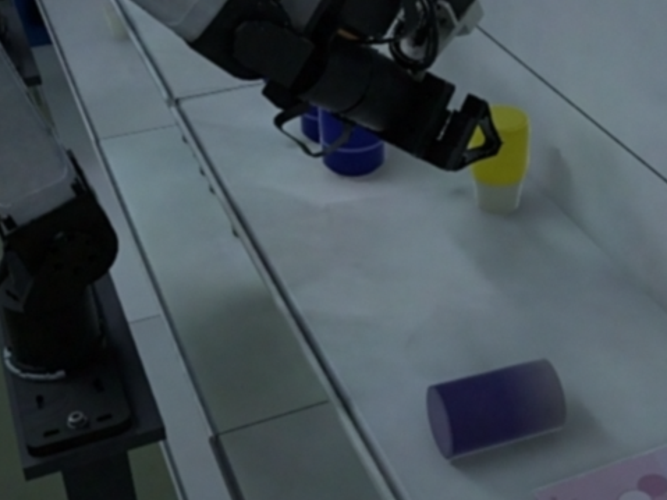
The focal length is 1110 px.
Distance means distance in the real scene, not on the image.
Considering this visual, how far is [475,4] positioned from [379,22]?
0.126 meters

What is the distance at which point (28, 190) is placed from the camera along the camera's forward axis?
2.471ft

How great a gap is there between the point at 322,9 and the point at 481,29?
378mm

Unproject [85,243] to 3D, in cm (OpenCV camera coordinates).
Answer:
(-16.7, -0.6, 78.2)

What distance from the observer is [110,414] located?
31.55 inches

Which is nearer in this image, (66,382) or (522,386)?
(522,386)

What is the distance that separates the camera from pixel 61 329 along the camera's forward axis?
2.690ft

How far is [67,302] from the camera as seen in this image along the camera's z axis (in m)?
0.799

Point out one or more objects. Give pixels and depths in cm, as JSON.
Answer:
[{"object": "small purple can", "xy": [467, 421], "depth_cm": 74.8}]

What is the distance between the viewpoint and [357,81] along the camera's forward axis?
817 mm

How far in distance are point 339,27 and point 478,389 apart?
273 millimetres

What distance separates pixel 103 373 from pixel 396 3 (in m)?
0.342

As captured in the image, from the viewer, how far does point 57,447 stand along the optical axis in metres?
0.785

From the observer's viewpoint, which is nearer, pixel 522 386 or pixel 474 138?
pixel 522 386

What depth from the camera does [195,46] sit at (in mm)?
744

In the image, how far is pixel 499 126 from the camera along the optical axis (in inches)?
38.72

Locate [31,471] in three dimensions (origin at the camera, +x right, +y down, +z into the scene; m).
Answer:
(-0.199, 0.147, 0.781)

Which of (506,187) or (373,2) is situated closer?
(373,2)
